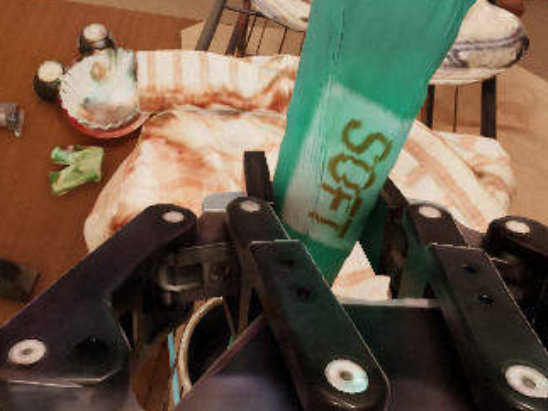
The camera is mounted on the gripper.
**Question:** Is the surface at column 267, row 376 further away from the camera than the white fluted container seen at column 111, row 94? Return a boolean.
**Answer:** False

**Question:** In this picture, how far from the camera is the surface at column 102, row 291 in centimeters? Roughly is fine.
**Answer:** 9

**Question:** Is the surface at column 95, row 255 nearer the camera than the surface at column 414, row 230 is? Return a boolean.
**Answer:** True

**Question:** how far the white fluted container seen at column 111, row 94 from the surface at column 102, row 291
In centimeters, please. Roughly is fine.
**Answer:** 79

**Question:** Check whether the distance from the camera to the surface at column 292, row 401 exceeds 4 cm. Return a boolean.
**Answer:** True

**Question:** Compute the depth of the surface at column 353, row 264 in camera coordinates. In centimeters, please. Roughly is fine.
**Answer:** 42

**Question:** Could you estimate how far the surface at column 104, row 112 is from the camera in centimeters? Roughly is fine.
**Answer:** 80

